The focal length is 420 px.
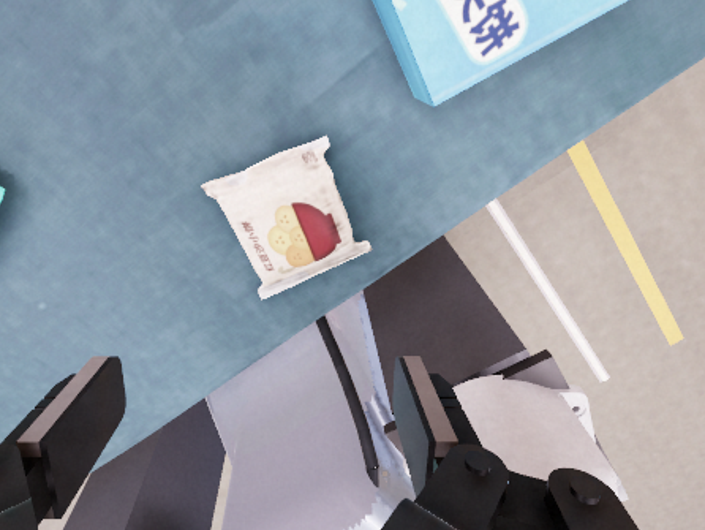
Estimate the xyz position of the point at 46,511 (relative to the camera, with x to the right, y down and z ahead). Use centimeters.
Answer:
(-7.1, 5.6, 9.4)

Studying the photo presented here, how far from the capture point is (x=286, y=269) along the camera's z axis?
0.315 meters

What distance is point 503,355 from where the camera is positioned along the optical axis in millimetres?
414

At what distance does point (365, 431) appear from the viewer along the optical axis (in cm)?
47.7

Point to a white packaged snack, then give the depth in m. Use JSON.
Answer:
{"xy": [267, 204], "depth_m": 0.285}

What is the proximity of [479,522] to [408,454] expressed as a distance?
0.040 meters

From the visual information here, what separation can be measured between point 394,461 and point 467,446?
49.2cm

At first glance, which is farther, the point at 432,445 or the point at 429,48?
the point at 429,48

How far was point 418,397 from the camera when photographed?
0.372 ft

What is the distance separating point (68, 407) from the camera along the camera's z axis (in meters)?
0.101

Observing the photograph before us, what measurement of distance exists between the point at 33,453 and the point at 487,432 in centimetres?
35.1

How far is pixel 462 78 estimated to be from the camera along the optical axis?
23.9cm

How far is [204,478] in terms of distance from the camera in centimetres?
66.1

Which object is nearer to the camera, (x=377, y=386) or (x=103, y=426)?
(x=103, y=426)

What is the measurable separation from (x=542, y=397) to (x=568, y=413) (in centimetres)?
2.2

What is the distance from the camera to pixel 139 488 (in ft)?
1.795

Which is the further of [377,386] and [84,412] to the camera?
[377,386]

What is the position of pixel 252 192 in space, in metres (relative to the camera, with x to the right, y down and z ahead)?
(-0.072, -0.052, 0.285)
